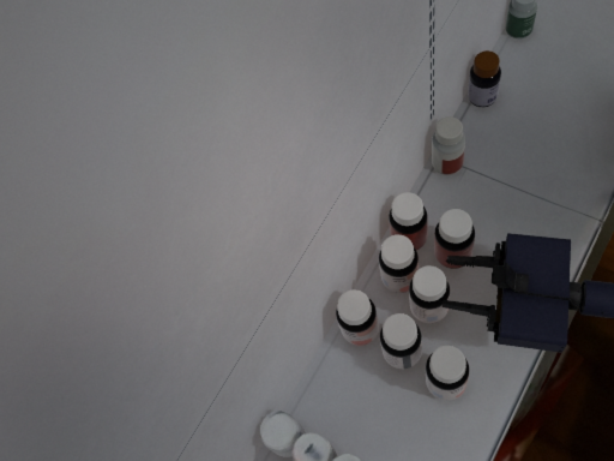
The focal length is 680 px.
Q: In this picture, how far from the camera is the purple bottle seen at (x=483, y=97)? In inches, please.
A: 45.7
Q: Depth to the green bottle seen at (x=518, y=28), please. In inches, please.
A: 47.7
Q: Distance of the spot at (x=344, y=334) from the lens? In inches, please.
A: 39.8
